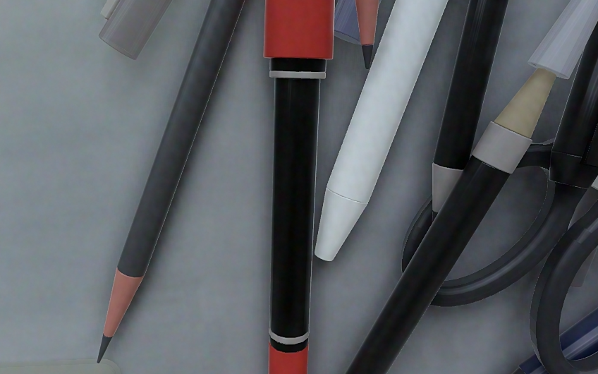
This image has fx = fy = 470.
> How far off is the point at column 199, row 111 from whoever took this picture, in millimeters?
Its depth is about 110 mm.
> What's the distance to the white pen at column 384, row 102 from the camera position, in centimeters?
The white pen at column 384, row 102 sits about 10.8 cm away.
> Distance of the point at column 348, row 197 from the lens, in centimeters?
Somewhere near 11.3 cm.
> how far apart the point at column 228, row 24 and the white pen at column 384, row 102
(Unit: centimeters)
Close to 4.0 cm.
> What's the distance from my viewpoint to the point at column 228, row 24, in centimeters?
I'd say 10.5 cm.
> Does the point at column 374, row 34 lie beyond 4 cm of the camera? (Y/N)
Y
